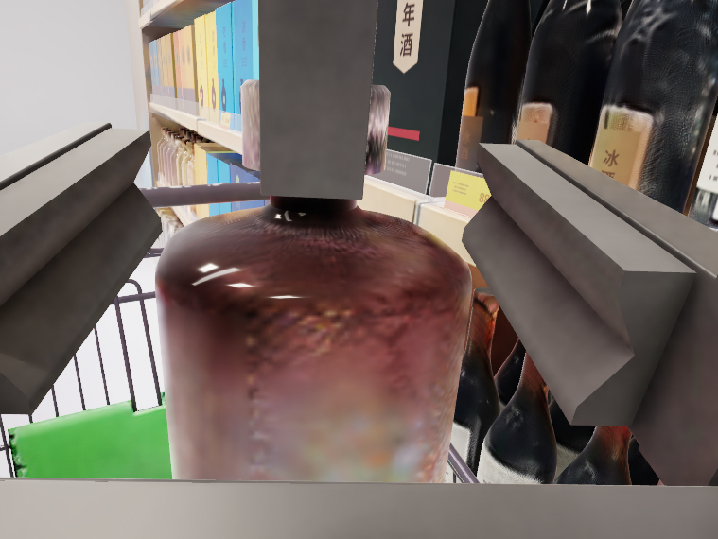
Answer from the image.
<question>For this image, determine the depth of pixel (638,146).
[A] 20 centimeters
[B] 37 centimeters</question>
<answer>B</answer>
<question>For this image, determine the depth of pixel (507,209).
[A] 10 centimeters
[B] 5 centimeters</question>
<answer>A</answer>
<question>For this image, determine the depth of pixel (499,200).
[A] 6 centimeters
[B] 31 centimeters
[C] 18 centimeters
[D] 10 centimeters</question>
<answer>D</answer>
<question>For this image, determine the depth of the bottle at (673,63).
[A] 63 centimeters
[B] 35 centimeters
[C] 112 centimeters</question>
<answer>B</answer>
<question>For this image, determine the depth of the grey wire shopping cart at (109,431).
[A] 100 centimeters
[B] 28 centimeters
[C] 53 centimeters
[D] 15 centimeters</question>
<answer>C</answer>
<question>For this image, determine the depth of pixel (475,114).
[A] 111 centimeters
[B] 51 centimeters
[C] 242 centimeters</question>
<answer>B</answer>
<question>Is pixel (538,183) in excess of 4 centimeters from the lens?
[A] No
[B] Yes</question>
<answer>B</answer>
